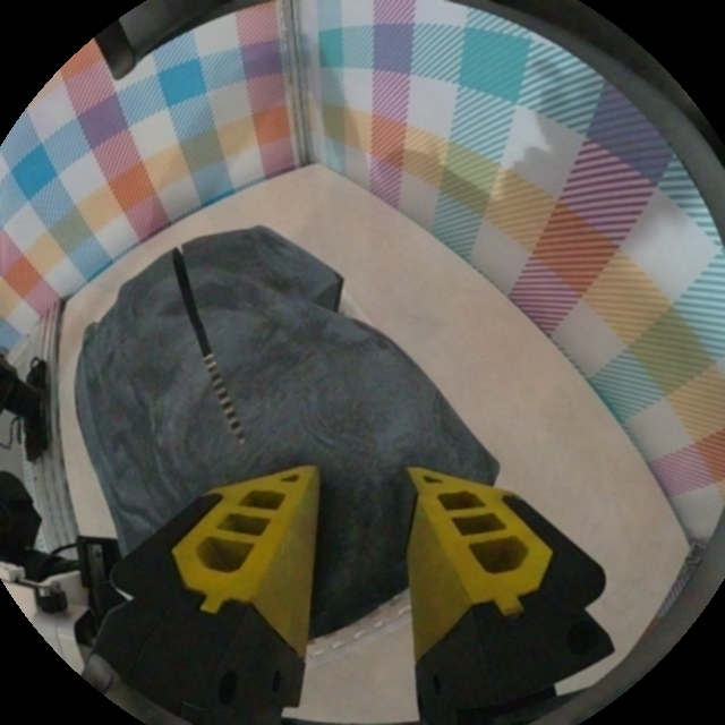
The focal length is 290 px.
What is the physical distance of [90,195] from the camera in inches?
13.36

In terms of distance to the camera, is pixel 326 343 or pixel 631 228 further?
pixel 631 228

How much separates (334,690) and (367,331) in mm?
349

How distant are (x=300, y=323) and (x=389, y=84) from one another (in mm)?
454

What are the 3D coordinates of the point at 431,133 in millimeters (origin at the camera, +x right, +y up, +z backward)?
(100, 335, -324)

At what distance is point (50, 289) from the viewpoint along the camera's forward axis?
0.389 meters

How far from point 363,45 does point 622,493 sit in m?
0.763

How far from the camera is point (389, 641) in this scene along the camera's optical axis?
188 millimetres

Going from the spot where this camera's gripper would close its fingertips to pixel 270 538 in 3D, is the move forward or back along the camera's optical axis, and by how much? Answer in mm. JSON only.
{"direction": "back", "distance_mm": 46}

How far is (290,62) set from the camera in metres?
0.368

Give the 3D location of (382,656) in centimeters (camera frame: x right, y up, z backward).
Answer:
(1.9, -28.7, -17.9)

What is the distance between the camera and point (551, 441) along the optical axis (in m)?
0.282

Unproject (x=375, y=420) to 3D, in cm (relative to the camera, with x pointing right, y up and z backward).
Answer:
(0.5, -2.3, -11.1)

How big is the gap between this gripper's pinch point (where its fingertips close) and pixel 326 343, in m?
0.066

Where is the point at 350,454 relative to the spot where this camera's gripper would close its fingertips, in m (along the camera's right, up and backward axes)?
(-0.004, 0.007, -0.007)

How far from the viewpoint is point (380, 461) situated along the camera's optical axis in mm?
100

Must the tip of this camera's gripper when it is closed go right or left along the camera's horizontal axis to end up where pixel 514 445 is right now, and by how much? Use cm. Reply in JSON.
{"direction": "right", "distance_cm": 16.9}

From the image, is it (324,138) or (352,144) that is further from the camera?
(324,138)

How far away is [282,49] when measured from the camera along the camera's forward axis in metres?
0.345

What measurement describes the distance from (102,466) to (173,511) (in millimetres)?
53

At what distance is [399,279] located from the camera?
393 mm

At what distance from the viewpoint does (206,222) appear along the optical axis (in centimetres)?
48.4

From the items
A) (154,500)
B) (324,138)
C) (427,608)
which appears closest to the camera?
(427,608)

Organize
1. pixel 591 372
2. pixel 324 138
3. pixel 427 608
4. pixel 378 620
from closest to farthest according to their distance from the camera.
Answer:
pixel 427 608
pixel 378 620
pixel 591 372
pixel 324 138

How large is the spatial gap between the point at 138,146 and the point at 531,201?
0.707 m

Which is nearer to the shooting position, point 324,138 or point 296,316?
point 296,316

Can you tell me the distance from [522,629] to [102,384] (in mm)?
172
